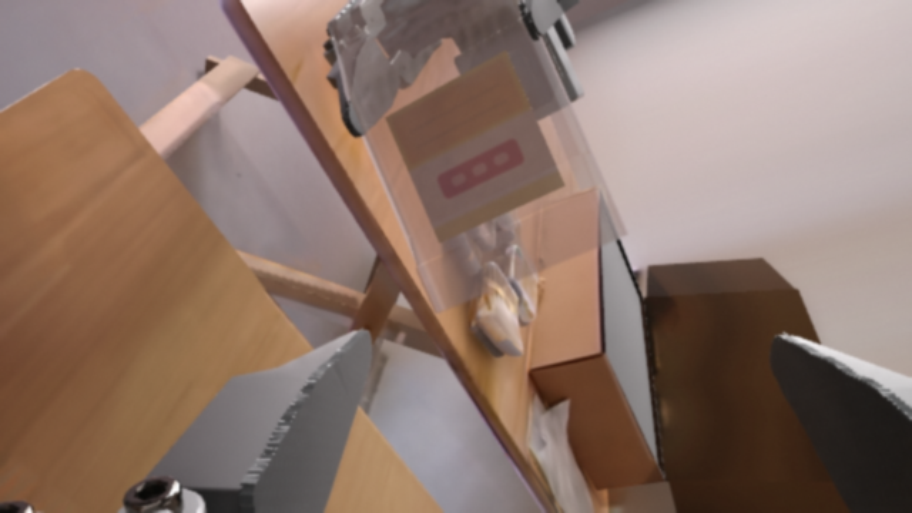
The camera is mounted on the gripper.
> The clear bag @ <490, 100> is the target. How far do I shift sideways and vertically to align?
I'd say 1.7 cm to the left and 4.3 cm up.
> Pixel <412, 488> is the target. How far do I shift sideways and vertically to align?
I'd say 7.1 cm to the left and 22.1 cm down.
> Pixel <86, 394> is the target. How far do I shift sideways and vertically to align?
I'd say 16.7 cm to the left and 6.6 cm down.
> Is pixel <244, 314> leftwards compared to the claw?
yes
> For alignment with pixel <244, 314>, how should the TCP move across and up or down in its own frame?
To line the gripper up with pixel <244, 314> in its own frame, it should move 14.4 cm to the left and 7.1 cm down.
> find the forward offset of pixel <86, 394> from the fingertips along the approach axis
8.1 cm or so.
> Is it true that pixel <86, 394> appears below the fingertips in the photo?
Yes.
